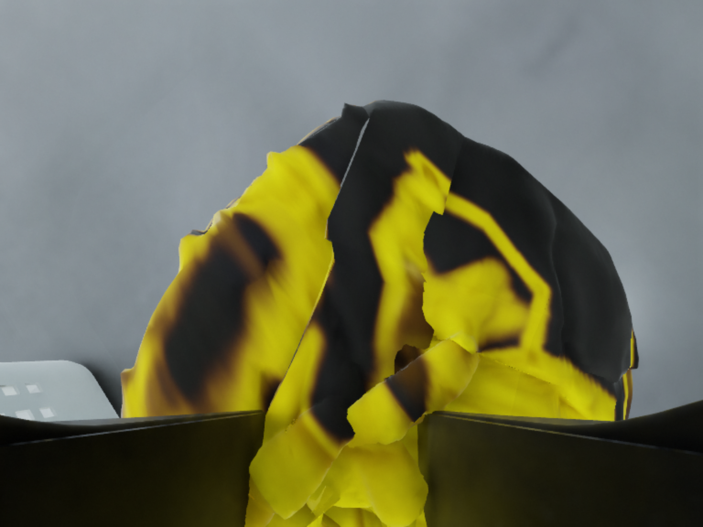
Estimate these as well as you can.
Prompt: Tell me the distance from the viewpoint to the spot at (x=143, y=523). Roughly is fine.
Response: 4 cm.

Prompt: What distance separates the spot at (x=675, y=236) from the camera? Roughly is fine.
Response: 29 cm.

Prompt: Under 50 cm from the camera, the spot at (x=663, y=61)?
Response: Yes.

Prompt: The spot at (x=223, y=361): more than 17 cm from the lens or not?
Response: No.

Prompt: What's the camera depth reading for the spot at (x=81, y=216)? Roughly is fine.
Response: 38 cm.

